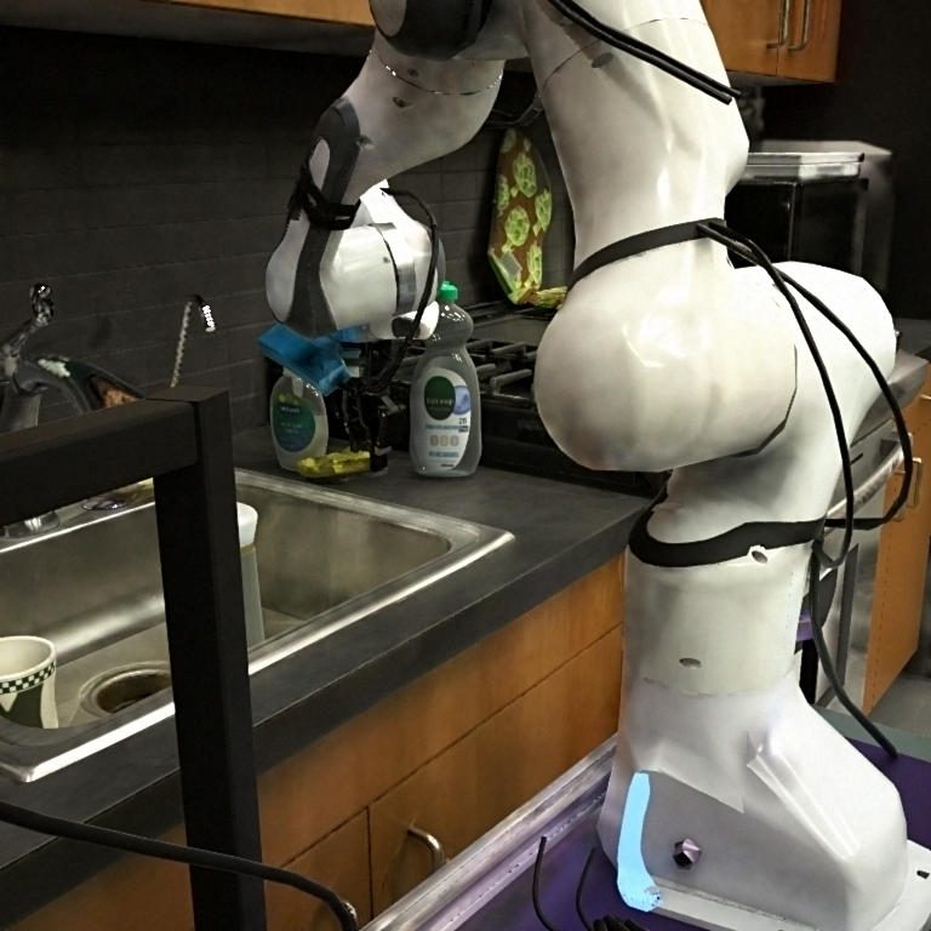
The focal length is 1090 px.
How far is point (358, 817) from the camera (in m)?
0.895
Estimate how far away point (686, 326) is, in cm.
57.5
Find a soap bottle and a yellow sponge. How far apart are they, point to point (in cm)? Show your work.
Soap bottle: pixel (451, 381), depth ≈ 125.9 cm
Yellow sponge: pixel (333, 466), depth ≈ 125.9 cm
Offset in the image plane ≈ 16.8 cm
Depth offset = 125.9 − 125.9 = 0.0 cm
Straight-line distance = √(offset in the image plane² + depth offset²) = √(16.8² + 0.0²) = 16.8 cm
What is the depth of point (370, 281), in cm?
105.5
